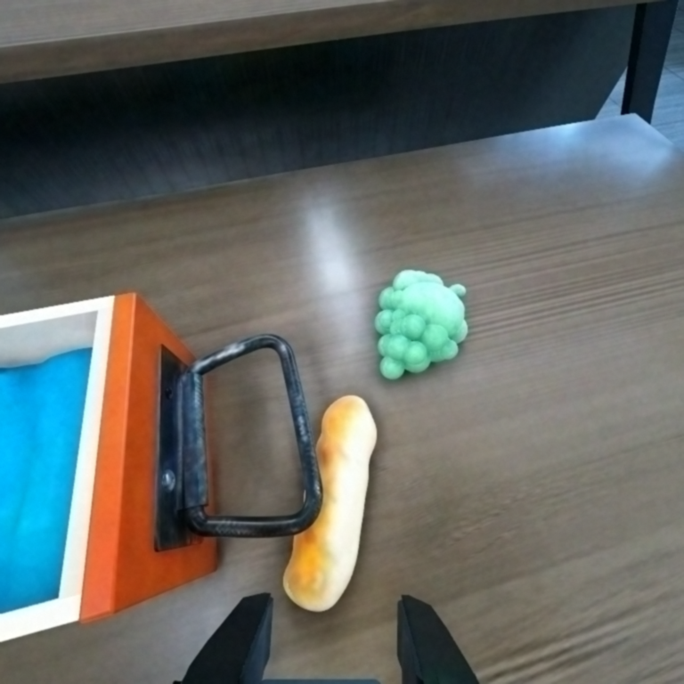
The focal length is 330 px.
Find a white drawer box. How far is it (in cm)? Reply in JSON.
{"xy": [166, 477], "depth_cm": 13.1}
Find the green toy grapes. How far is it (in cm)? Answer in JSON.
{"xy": [422, 301], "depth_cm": 19.9}
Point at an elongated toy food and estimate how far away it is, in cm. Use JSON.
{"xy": [334, 545], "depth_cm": 14.9}
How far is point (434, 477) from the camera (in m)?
0.19
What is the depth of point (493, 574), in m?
0.17
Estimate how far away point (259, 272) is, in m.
0.26
